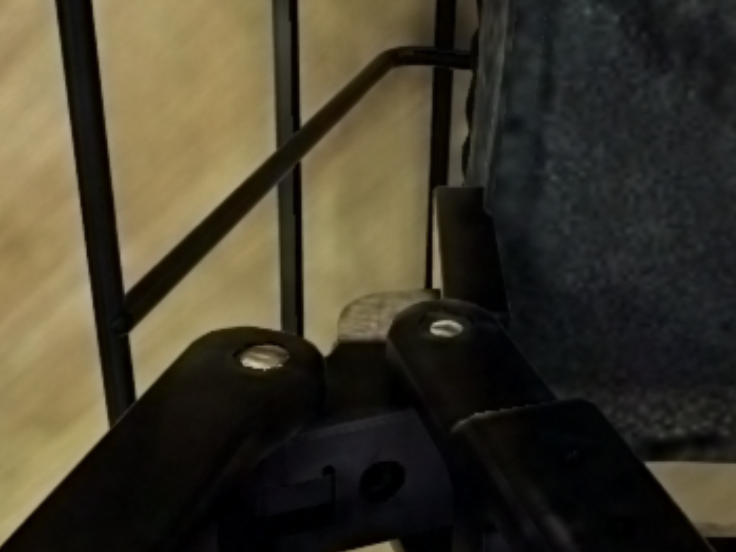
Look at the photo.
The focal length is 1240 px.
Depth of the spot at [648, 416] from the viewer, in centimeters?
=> The spot at [648, 416] sits about 16.3cm away.
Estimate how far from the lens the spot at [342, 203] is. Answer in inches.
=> 10.4in or so.
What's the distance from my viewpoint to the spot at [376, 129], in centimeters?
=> About 25.4cm from the camera.
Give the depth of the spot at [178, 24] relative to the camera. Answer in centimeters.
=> It's roughly 25.4cm from the lens.
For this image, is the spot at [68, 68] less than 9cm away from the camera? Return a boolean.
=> false
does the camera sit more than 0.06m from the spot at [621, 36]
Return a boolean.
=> true
